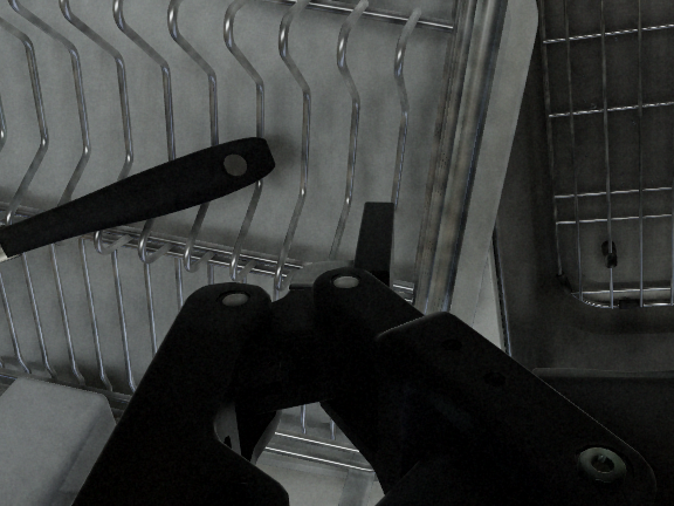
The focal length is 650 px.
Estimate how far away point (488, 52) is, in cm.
18.5
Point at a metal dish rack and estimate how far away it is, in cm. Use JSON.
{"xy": [441, 231], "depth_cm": 21.7}
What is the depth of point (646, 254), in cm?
61.6
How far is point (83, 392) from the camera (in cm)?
40.2
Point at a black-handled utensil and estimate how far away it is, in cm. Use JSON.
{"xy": [123, 197], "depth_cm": 30.3}
